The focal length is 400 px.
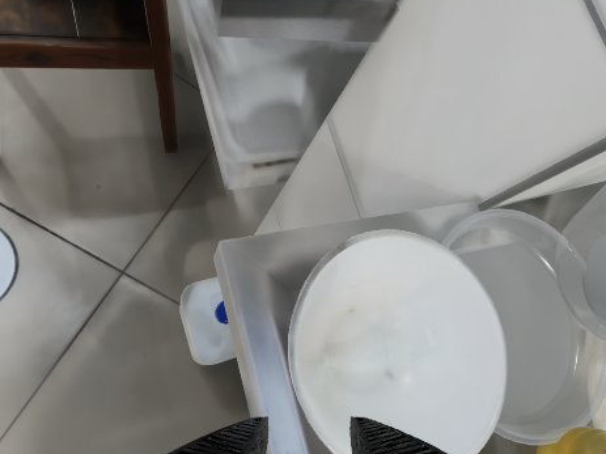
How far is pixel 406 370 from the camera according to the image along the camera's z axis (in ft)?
0.86

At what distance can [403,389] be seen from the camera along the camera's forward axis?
25.5 cm

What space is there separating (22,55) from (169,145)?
40.1 cm

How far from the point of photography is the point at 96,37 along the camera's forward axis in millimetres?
739

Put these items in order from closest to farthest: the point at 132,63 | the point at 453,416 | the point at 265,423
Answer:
1. the point at 265,423
2. the point at 453,416
3. the point at 132,63

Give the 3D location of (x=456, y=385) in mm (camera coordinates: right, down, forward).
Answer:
(98, 101, 241)

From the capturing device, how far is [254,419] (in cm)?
14.9

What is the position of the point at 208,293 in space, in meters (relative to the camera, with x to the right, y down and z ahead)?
(-0.180, 0.132, 0.761)

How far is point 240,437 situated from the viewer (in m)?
0.13

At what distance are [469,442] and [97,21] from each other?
854 millimetres

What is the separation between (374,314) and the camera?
274 mm

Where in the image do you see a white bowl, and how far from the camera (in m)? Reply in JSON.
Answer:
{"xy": [373, 296], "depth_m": 0.270}

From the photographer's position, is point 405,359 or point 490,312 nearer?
point 490,312

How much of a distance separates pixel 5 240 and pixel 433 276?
1031 mm

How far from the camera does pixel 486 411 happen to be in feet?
0.71

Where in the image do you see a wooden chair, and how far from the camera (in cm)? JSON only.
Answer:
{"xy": [8, 18], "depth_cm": 70.2}

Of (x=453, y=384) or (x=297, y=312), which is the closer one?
(x=297, y=312)

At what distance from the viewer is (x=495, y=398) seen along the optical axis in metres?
0.22

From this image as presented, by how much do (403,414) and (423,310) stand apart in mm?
69
